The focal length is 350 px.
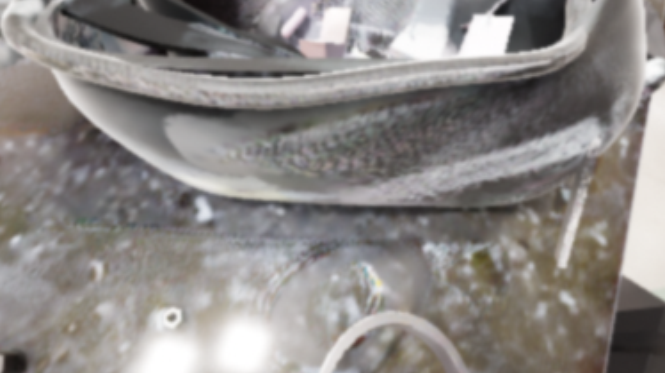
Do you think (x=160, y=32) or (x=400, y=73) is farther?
(x=160, y=32)

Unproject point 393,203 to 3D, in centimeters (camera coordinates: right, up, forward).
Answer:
(3.1, -0.9, 17.2)

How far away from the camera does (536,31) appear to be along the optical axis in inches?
7.31

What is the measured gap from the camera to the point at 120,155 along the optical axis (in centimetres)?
20.3

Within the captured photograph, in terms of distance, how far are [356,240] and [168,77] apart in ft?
0.390

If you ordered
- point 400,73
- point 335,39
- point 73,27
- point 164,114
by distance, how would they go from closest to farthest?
point 400,73
point 164,114
point 73,27
point 335,39

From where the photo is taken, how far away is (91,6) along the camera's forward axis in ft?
0.396

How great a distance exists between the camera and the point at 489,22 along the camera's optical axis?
15.9 cm

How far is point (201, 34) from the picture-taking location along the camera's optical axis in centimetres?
12.8

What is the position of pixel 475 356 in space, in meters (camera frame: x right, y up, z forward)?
(0.066, -0.078, 0.156)

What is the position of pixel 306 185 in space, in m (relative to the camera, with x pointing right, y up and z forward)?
(-0.010, 0.000, 0.143)

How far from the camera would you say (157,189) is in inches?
7.65

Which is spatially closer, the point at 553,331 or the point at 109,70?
the point at 109,70

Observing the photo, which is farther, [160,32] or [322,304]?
[322,304]

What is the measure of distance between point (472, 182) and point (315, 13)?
0.145 metres

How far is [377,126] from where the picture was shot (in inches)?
4.14

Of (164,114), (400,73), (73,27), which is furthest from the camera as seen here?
(73,27)

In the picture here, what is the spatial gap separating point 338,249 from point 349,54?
0.119 metres

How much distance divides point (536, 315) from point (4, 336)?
247 millimetres

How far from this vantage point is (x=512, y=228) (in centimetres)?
18.0

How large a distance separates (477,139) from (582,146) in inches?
1.69

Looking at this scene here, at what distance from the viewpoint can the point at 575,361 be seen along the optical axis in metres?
0.153

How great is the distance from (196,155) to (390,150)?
0.068m
